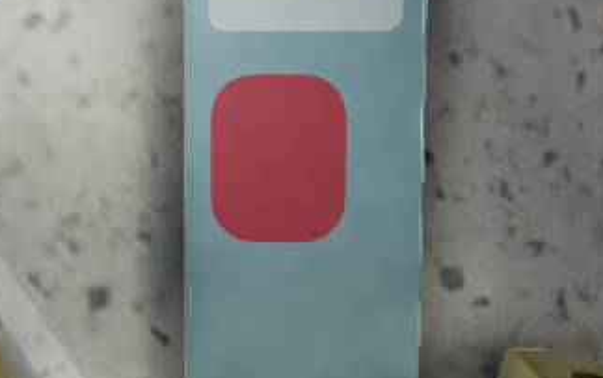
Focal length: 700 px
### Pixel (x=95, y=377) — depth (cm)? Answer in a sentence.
Looking through the camera, pixel (x=95, y=377) is about 10.1 centimeters away.

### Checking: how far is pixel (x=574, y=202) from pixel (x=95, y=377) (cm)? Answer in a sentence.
The distance from pixel (x=574, y=202) to pixel (x=95, y=377) is 7.1 centimeters.

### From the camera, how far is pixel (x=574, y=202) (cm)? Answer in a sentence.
Looking through the camera, pixel (x=574, y=202) is about 10.0 centimeters away.

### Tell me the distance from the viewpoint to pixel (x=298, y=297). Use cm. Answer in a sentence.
The distance from the camera to pixel (x=298, y=297) is 8.6 centimeters.

